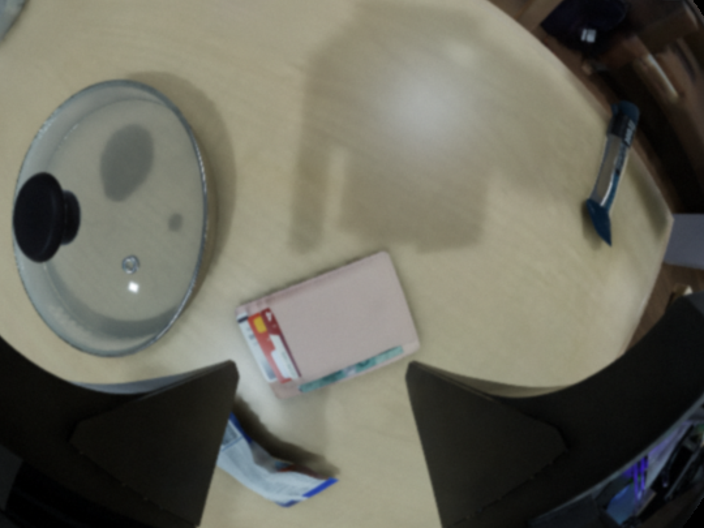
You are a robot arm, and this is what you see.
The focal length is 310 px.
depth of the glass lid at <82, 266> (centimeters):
14.0
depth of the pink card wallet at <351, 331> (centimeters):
19.9
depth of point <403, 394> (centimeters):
22.4
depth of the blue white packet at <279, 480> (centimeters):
20.0
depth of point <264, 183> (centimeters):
19.6
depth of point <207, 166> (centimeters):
18.1
